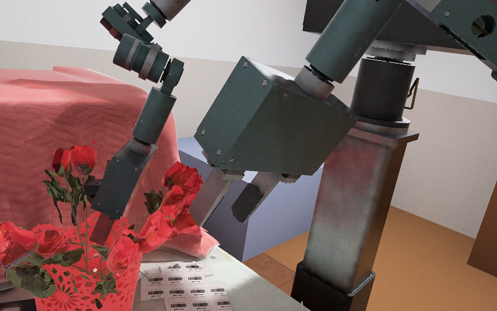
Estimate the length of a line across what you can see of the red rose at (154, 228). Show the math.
Physical size ~ 3.8 cm
Endpoints: (148, 217), (164, 243)
Size in the image = sqrt((164 - 148)**2 + (243 - 217)**2) = 31 px
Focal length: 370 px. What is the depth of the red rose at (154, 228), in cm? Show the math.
Depth = focal length * physical size / size in the image = 370 * 3.8 / 31 = 45.4 cm
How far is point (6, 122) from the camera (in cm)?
57.3
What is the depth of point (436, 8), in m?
0.32
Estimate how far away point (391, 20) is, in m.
0.63
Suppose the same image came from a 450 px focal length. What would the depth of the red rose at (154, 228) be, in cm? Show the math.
Depth = focal length * physical size / size in the image = 450 * 3.8 / 31 = 55.2 cm
